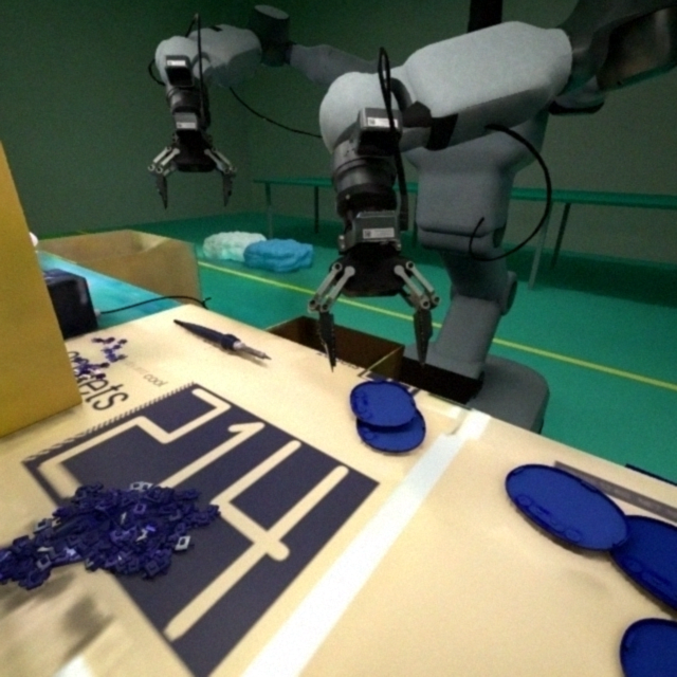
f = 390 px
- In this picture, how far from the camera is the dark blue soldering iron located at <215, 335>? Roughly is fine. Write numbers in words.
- Fifty-two centimetres.
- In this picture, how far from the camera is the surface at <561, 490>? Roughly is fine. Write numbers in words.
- Thirty centimetres.
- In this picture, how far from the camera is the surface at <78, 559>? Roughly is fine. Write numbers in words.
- Twenty-four centimetres.
